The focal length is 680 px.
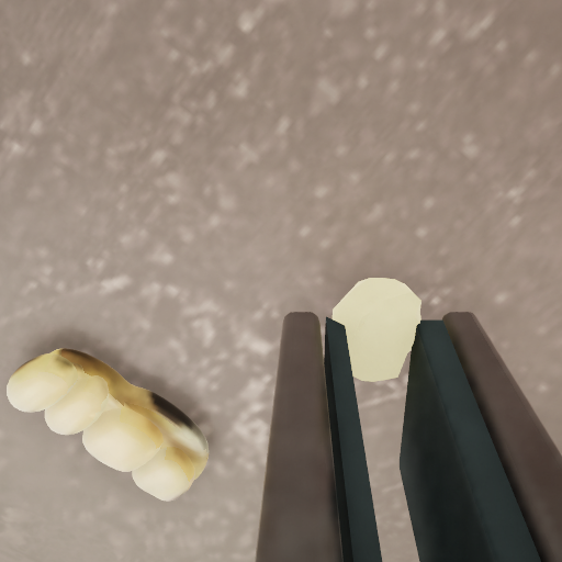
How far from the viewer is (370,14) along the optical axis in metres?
0.087

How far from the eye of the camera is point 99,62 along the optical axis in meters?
0.090

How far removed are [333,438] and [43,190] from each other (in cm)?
5.9

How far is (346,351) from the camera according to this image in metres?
0.070

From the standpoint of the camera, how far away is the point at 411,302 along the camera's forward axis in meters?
0.074

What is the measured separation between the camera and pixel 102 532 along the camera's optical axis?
13.3 cm

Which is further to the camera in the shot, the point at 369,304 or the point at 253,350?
the point at 253,350

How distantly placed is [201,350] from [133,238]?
22 mm

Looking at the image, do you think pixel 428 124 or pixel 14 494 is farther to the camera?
pixel 14 494

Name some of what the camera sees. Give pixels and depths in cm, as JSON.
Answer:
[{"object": "beige dental bridge", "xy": [143, 437], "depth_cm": 10.8}, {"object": "small beige slab", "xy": [377, 307], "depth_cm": 7.2}]

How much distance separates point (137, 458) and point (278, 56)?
0.215 ft

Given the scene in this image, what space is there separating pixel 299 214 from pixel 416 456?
0.136 ft

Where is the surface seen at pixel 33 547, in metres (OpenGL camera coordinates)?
(-0.049, -0.053, -0.135)

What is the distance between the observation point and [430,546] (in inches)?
2.60

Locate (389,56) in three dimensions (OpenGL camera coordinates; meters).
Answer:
(0.014, 0.030, -0.090)

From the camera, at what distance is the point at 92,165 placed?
0.097 m

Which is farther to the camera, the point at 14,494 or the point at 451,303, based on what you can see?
the point at 14,494

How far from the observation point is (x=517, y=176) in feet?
0.320
